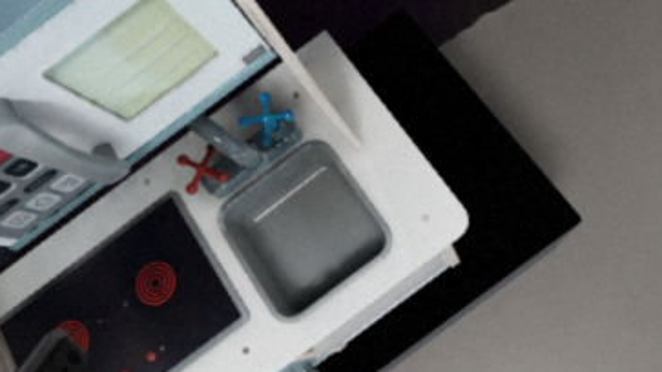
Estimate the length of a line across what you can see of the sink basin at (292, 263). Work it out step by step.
True size ≈ 16.2 cm
Edges: (246, 272), (361, 188)
Size in pixels = √((361 - 246)² + (272 - 188)²) = 142 px
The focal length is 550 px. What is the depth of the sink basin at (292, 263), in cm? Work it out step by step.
Distance from the camera = focal length · true size / size in pixels = 550 · 16.2 / 142 = 62.7 cm
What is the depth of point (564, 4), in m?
1.477
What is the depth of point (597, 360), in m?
1.273
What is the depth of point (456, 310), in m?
0.944
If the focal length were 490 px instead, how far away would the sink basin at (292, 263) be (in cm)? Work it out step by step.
Distance from the camera = focal length · true size / size in pixels = 490 · 16.2 / 142 = 55.9 cm
